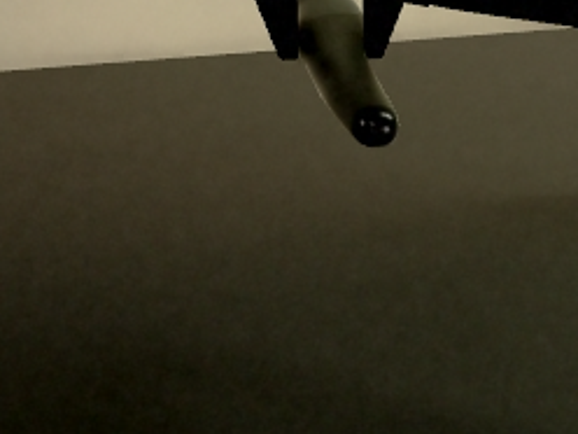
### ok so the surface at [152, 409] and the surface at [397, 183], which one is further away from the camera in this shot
surface at [397, 183]

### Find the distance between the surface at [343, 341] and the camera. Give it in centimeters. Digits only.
51

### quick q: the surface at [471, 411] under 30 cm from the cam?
No

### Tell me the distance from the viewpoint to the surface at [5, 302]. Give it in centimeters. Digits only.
53

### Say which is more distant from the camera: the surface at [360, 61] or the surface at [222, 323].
surface at [222, 323]

